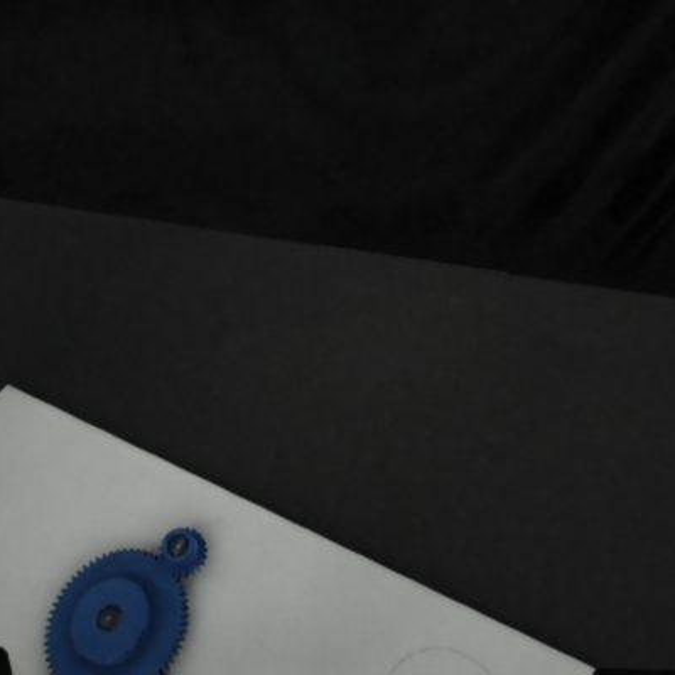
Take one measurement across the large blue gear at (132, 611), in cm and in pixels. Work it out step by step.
Physical size ≈ 6.2 cm
Edge pixels: (49, 611), (185, 611)
Size in the image = 185 − 49 = 136 px
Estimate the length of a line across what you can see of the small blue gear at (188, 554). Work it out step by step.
Physical size ≈ 2.3 cm
Edge pixels: (162, 541), (204, 562)
Size in the image = √((204 − 162)² + (562 − 541)²) = 47 px
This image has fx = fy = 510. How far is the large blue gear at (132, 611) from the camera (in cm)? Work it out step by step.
Distance from the camera = focal length × physical size ÷ size in the image = 510 × 6.2 ÷ 136 = 23.2 cm
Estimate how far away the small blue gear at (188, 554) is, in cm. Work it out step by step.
Distance from the camera = focal length × physical size ÷ size in the image = 510 × 2.3 ÷ 47 = 25.0 cm
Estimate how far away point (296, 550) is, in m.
0.259
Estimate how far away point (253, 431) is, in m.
0.304
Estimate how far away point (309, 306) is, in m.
0.362
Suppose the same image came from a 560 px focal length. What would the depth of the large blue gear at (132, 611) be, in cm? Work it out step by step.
Distance from the camera = focal length × physical size ÷ size in the image = 560 × 6.2 ÷ 136 = 25.5 cm
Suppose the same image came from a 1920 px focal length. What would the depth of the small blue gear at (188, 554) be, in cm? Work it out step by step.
Distance from the camera = focal length × physical size ÷ size in the image = 1920 × 2.3 ÷ 47 = 94.0 cm
